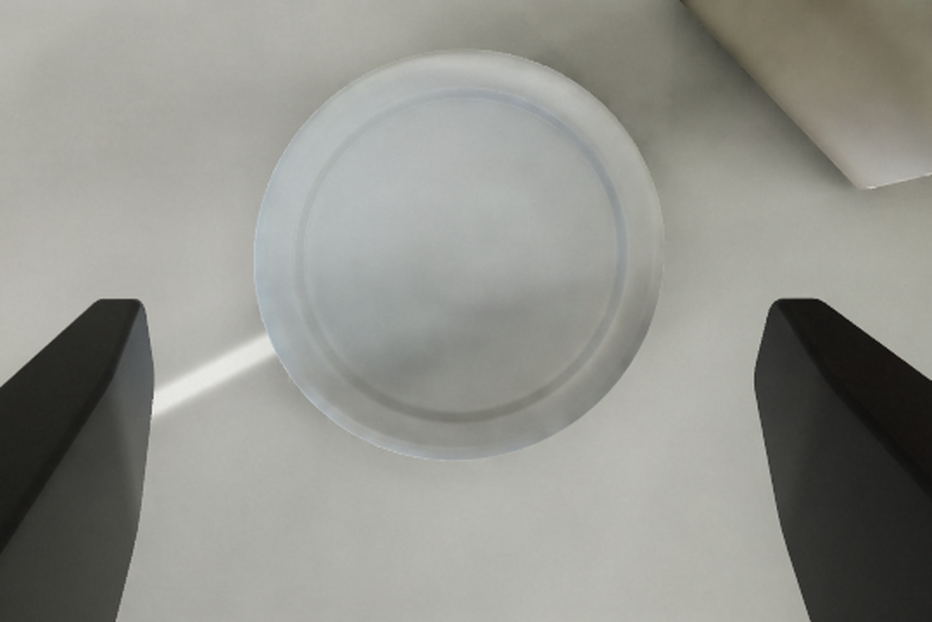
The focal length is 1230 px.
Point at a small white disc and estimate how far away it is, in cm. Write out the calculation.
Pixel: (425, 263)
Endpoints: (459, 50), (459, 461)
Apparent size = 461 - 50 = 411 px
Real size ≈ 4.0 cm
Distance = focal length × real size / apparent size = 1230 × 4.0 / 411 = 12.0 cm
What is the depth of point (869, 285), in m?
0.169
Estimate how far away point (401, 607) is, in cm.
16.8
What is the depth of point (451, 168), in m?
0.122
